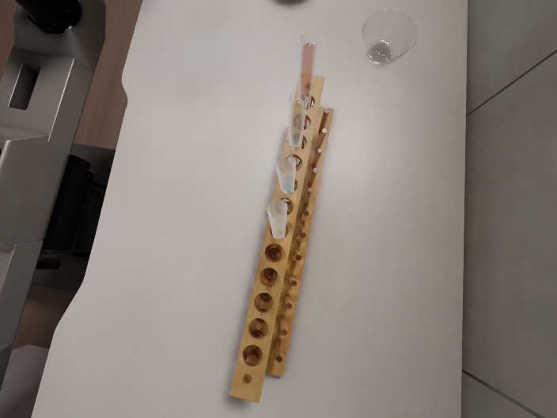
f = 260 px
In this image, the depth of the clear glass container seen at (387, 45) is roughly 465 mm.
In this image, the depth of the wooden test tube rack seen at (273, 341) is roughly 361 mm.
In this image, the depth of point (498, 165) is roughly 384 mm.
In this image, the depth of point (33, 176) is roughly 416 mm.
